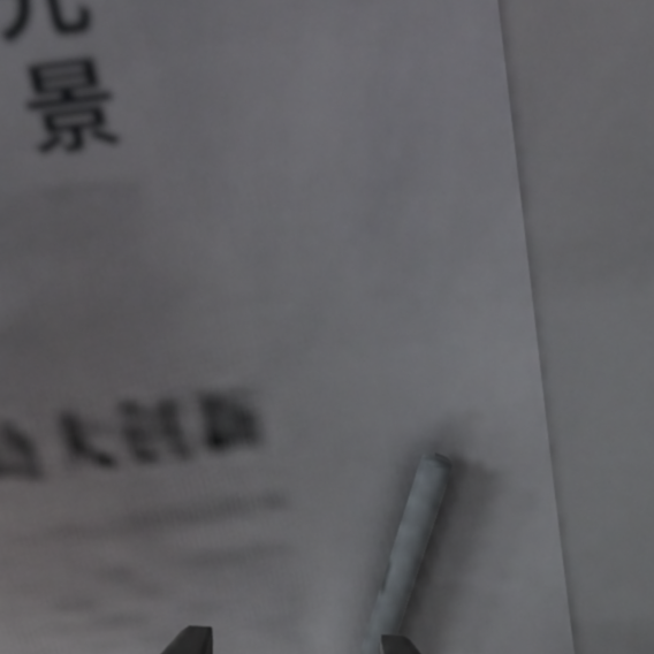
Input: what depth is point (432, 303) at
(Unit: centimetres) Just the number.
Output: 13.5
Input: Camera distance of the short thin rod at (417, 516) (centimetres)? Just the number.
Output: 14.1
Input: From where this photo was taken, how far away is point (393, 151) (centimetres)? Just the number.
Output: 12.7
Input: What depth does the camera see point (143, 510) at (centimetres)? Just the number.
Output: 14.7
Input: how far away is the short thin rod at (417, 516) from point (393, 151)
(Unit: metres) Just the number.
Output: 0.050
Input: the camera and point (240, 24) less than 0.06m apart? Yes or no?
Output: No
